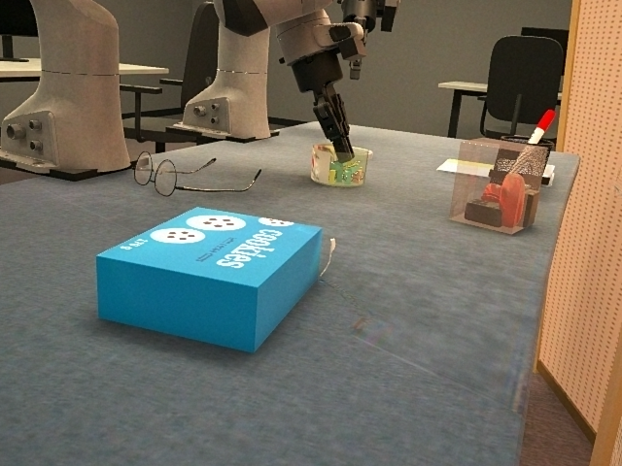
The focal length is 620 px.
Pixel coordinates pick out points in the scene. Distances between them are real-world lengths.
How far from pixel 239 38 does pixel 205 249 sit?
915 mm

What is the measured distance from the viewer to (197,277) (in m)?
0.44

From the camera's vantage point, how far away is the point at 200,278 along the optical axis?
441 mm

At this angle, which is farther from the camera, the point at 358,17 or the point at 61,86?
the point at 358,17

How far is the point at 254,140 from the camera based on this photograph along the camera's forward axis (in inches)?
53.61

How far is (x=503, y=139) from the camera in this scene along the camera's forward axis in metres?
1.04

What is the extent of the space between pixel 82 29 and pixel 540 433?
150.6 centimetres

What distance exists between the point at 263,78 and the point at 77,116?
54.8 centimetres

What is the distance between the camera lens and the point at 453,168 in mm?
1209

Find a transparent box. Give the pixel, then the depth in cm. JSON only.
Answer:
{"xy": [501, 204], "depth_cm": 80.7}

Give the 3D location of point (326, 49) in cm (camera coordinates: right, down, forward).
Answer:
(2.3, -28.5, 96.3)

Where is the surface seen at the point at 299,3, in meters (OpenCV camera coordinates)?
(-0.016, -0.321, 0.864)

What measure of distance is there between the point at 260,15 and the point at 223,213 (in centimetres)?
37.8

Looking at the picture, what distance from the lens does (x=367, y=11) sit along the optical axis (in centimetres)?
136.2

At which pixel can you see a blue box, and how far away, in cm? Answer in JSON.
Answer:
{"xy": [178, 283], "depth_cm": 44.9}

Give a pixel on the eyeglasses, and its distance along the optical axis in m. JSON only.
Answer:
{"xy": [161, 182], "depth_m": 0.856}

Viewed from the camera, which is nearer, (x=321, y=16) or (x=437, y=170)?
(x=321, y=16)

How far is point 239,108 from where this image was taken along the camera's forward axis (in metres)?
1.34

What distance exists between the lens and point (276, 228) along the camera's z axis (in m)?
0.57

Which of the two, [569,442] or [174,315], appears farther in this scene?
[569,442]
